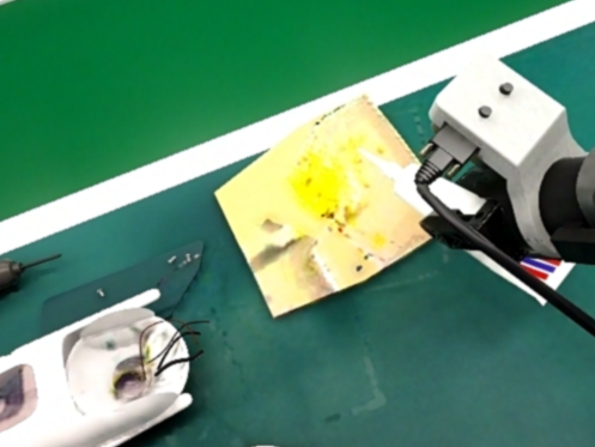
### Need depth of pixel (592, 435) from the camera. (in mm) Reply in plain English.
In camera coordinates, pixel (592, 435) has a depth of 337mm.

### Depth check: is pixel (297, 42) in front of pixel (439, 308) from the camera's point of view? True or false?
False

### Tell me if pixel (484, 40) is nearer to the camera than 400mm. True or false?
False

